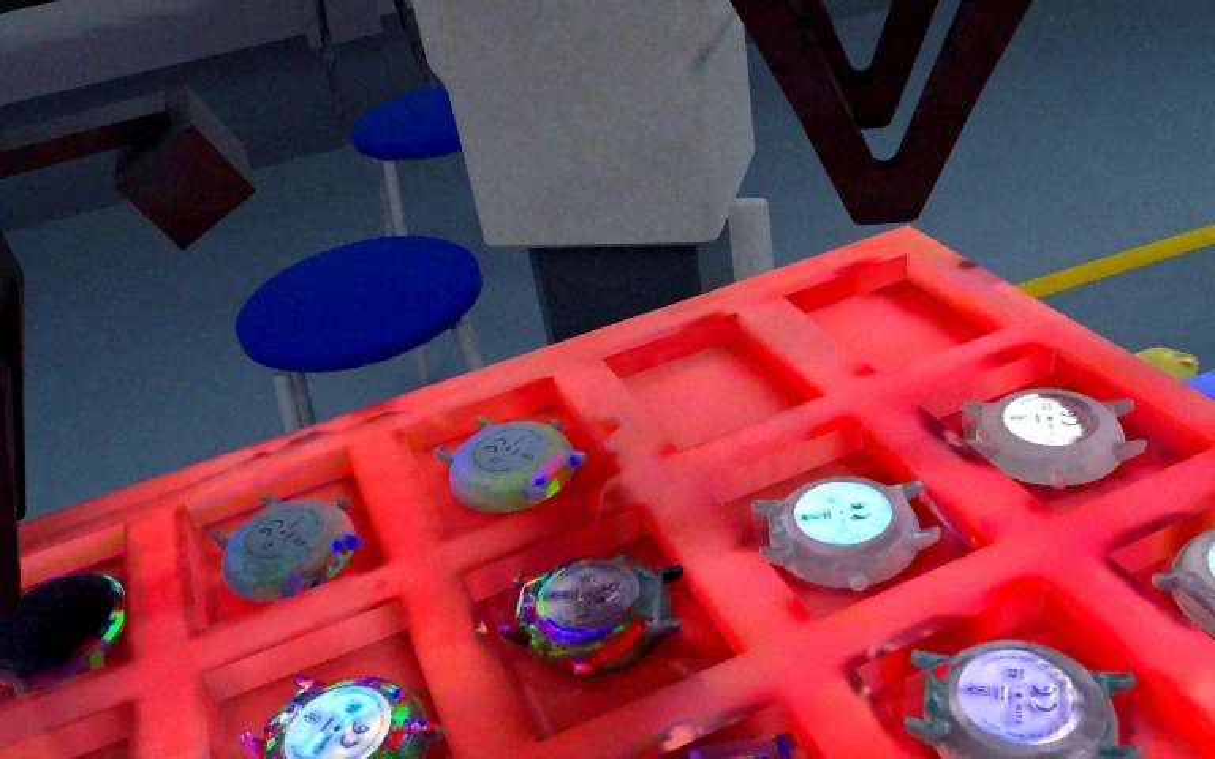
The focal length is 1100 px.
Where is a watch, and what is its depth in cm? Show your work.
Position in the image: (575, 612)
Opposite edges: (500, 613), (680, 619)
Size in the image = √((680 - 500)² + (619 - 613)²) = 180 px
Actual size ≈ 5.1 cm
Depth = focal length × actual size / size in the image = 1100 × 5.1 / 180 = 31.2 cm
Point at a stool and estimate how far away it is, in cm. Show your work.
Position in the image: (432, 291)
Opposite edges: (253, 359), (482, 283)
Size in the image = √((482 - 253)² + (359 - 283)²) = 241 px
Actual size ≈ 29.3 cm
Depth = focal length × actual size / size in the image = 1100 × 29.3 / 241 = 133.7 cm
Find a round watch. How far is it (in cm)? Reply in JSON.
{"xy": [476, 473], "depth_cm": 36.0}
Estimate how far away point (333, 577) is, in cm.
34.3
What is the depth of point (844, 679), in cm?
26.5
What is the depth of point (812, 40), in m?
0.22
